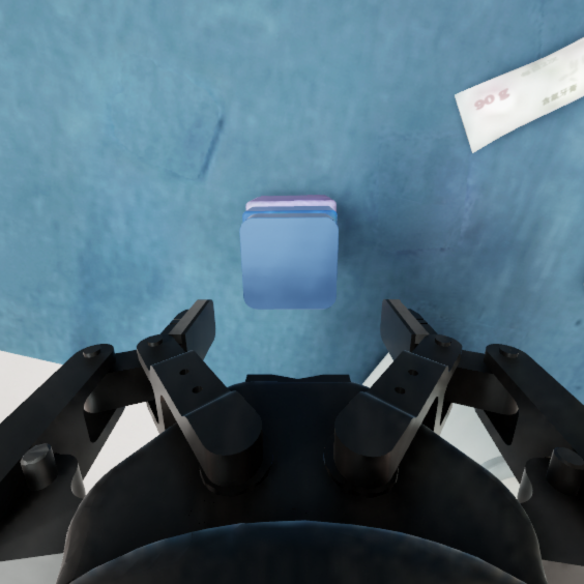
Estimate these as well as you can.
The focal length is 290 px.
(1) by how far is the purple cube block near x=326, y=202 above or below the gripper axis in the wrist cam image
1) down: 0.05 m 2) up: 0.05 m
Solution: 2
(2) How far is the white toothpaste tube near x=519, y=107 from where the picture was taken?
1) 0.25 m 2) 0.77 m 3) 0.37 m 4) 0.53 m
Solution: 1
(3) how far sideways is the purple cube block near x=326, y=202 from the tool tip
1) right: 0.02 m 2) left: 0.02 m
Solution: 1
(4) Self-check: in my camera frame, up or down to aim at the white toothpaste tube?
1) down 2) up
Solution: 2
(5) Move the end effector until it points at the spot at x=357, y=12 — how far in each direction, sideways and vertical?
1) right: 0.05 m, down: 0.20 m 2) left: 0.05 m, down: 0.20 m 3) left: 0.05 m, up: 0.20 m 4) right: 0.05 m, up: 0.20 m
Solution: 4
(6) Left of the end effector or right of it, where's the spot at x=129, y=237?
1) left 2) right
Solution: 1
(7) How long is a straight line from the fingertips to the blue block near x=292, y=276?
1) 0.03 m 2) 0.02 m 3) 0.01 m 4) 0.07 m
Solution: 1
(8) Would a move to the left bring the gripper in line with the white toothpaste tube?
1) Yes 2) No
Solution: 2
